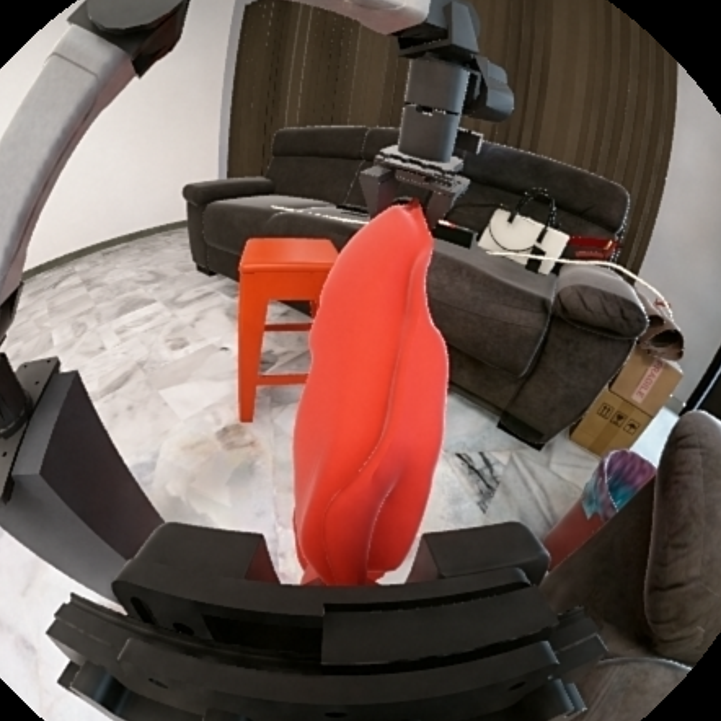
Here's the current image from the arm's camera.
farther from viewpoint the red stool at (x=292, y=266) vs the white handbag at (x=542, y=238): white handbag
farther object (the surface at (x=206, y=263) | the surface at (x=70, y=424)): surface at (x=206, y=263)
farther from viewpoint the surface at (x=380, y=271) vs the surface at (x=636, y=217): surface at (x=636, y=217)
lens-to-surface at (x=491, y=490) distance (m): 0.782
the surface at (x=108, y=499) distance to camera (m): 0.255
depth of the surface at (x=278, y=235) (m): 1.191
